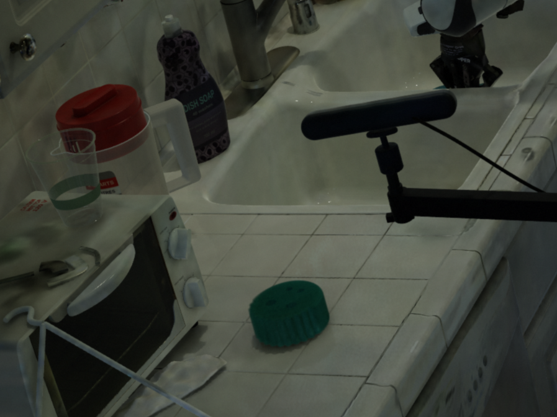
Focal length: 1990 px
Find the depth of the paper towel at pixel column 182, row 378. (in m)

2.53 m.

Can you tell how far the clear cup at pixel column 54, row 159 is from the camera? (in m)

2.56 m.

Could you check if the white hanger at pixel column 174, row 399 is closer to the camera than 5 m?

Yep.

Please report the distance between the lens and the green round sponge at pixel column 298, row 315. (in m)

2.54 m.

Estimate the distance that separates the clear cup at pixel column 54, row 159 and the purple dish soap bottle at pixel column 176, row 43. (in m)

0.51 m.

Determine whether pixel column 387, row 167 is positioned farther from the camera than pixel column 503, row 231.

Nope.

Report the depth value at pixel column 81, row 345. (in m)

2.33 m.

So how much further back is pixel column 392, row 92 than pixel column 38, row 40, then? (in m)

0.92 m.

